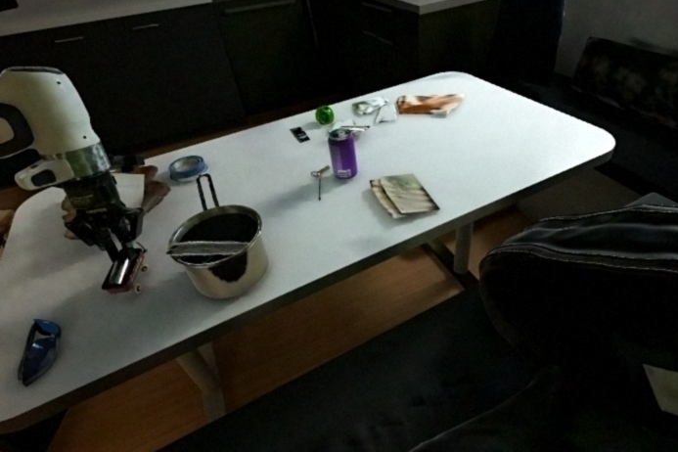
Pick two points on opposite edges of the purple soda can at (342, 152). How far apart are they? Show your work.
Real span ~ 13.2 cm
Edges: (339, 128), (346, 179)
Span in pixels = sqrt((346 - 339)**2 + (179 - 128)**2) = 51 px
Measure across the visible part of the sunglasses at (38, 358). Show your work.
Real span ~ 10.9 cm
Edges: (31, 384), (49, 321)
Span in pixels = sqrt((49 - 31)**2 + (384 - 321)**2) = 66 px
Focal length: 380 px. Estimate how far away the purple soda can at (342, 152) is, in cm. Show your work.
Distance from the camera = focal length * real span / span in pixels = 380 * 13.2 / 51 = 98.4 cm
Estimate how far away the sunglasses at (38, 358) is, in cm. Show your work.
Distance from the camera = focal length * real span / span in pixels = 380 * 10.9 / 66 = 62.8 cm
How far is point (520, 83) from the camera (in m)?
1.95
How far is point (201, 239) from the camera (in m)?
0.79
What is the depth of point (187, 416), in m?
1.30
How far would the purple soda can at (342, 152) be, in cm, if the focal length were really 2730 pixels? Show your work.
Distance from the camera = focal length * real span / span in pixels = 2730 * 13.2 / 51 = 706.6 cm
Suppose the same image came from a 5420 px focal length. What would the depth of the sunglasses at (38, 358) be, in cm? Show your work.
Distance from the camera = focal length * real span / span in pixels = 5420 * 10.9 / 66 = 895.1 cm
